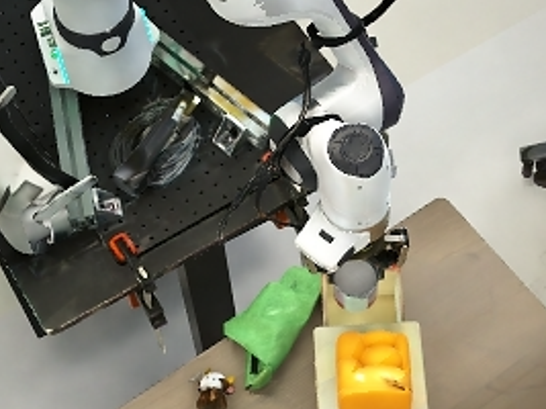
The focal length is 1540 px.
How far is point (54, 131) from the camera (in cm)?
240.6
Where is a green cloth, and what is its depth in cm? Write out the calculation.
Location: (283, 309)
Edge pixels: (247, 306), (294, 340)
Apparent size = √((294 − 247)² + (340 − 306)²) = 58 px
Real size ≈ 8.7 cm
Distance = focal length × real size / apparent size = 1540 × 8.7 / 58 = 231.0 cm
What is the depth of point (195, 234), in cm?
230.2
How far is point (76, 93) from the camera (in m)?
2.421
